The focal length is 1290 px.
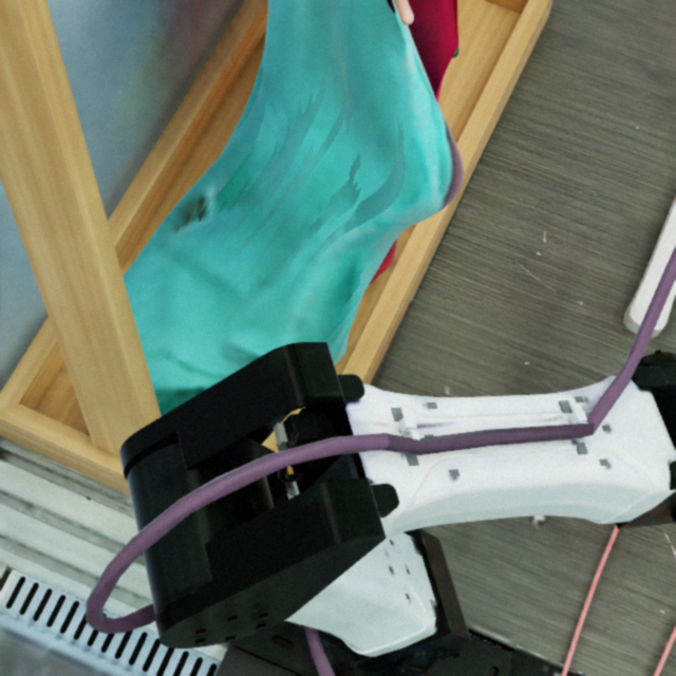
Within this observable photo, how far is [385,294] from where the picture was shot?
1000 millimetres

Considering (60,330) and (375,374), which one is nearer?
(60,330)

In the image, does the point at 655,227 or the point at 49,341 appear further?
the point at 655,227

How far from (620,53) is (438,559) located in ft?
1.887

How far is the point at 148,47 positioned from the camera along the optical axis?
3.206 feet

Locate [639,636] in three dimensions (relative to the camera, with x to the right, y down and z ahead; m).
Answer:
(0.218, 0.216, 0.936)

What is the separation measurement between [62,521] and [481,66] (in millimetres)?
535

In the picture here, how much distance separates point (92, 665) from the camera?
0.912 m

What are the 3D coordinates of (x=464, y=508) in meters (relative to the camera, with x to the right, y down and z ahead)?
(0.056, 0.076, 0.575)

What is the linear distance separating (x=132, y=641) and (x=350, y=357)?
0.271 m

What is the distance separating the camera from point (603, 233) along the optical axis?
108.4cm

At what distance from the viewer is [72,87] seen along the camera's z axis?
87.9cm

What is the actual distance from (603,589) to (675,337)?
22.2cm

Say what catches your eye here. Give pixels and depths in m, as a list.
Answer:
- pink hanger (569, 659): 0.918 m

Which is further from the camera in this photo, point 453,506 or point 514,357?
point 514,357

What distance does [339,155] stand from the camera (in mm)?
750

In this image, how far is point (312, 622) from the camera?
687 mm

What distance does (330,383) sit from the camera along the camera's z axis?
21.18 inches
